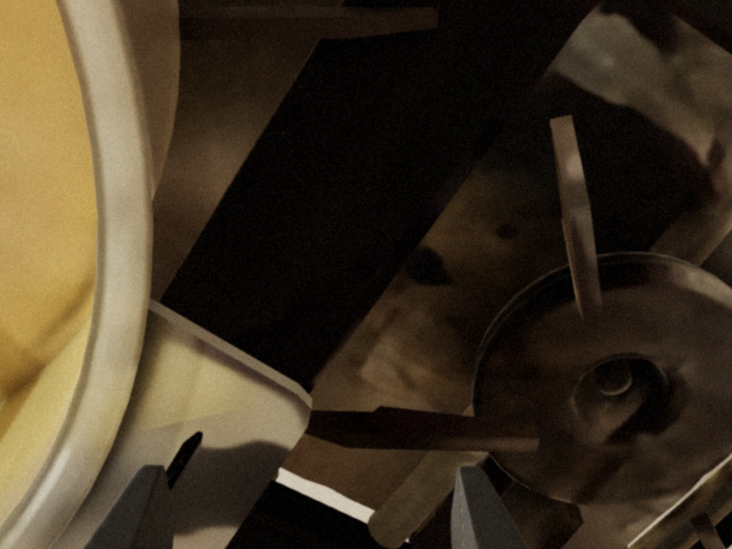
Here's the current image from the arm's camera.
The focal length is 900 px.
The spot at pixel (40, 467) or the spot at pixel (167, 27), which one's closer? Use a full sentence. The spot at pixel (167, 27) and the spot at pixel (40, 467) differ in depth, and the closer of them is the spot at pixel (40, 467).
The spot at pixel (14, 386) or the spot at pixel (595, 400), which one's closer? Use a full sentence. The spot at pixel (595, 400) and the spot at pixel (14, 386) differ in depth, and the closer of them is the spot at pixel (14, 386).
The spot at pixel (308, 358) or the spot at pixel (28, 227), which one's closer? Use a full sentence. The spot at pixel (28, 227) and the spot at pixel (308, 358) differ in depth, and the closer of them is the spot at pixel (28, 227).
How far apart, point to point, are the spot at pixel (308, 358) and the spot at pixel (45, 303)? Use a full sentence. The spot at pixel (308, 358) and the spot at pixel (45, 303) sit about 11.0 cm from each other.
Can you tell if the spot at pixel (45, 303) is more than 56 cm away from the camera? no
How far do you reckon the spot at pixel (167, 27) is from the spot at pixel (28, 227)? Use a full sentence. The spot at pixel (28, 227) lies at a distance from the spot at pixel (167, 27) of about 7.1 cm.
